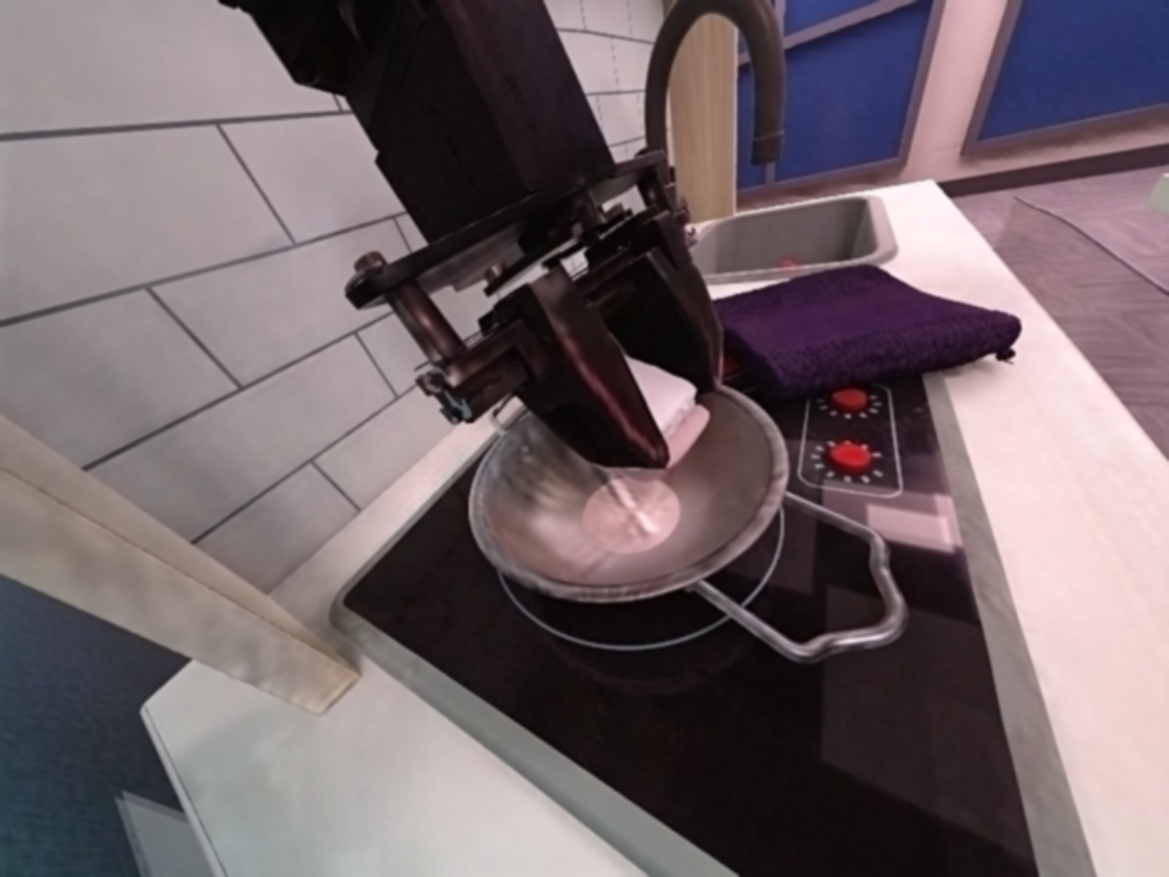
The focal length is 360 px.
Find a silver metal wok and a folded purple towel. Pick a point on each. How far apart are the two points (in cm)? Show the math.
Silver metal wok: at (687, 515), depth ≈ 12.6 cm
Folded purple towel: at (845, 328), depth ≈ 16.3 cm
Offset across the image ≈ 11.2 cm
Depth offset = 16.3 - 12.6 = 3.7 cm
Distance = √(offset across the image² + depth offset²) = √(11.2² + 3.7²) = 11.8 cm
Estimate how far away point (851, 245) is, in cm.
41.4
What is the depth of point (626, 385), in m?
0.082
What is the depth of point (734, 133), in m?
0.436
